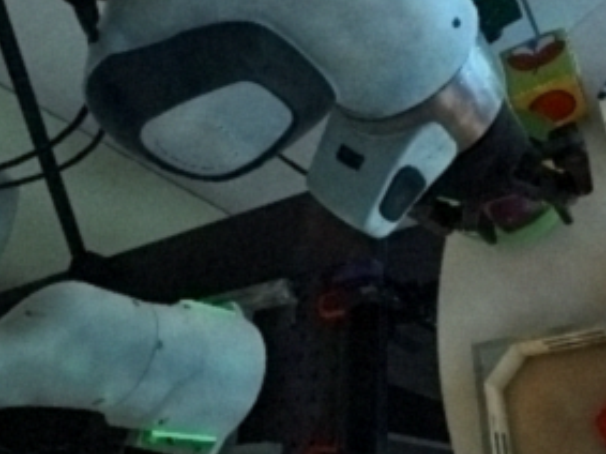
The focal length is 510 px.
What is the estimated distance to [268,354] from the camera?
71.2cm

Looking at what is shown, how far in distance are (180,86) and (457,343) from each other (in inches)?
16.87

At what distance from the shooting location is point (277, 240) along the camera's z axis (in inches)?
32.10

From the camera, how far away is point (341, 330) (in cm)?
65.0

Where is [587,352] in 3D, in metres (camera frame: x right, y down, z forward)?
(0.271, 0.119, 0.441)

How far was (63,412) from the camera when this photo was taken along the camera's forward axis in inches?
37.85

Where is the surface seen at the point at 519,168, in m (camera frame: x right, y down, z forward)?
(0.149, -0.040, 0.320)

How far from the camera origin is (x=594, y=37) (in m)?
0.57

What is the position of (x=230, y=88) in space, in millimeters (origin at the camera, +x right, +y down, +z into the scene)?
(-26, -57, 215)

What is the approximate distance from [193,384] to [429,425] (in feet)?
1.46

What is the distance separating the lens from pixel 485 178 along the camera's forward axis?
11.51 inches

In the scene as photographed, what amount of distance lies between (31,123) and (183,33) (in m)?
0.81

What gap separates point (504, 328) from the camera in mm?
509

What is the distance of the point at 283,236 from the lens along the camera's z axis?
31.90 inches

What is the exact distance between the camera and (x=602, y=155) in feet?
1.66
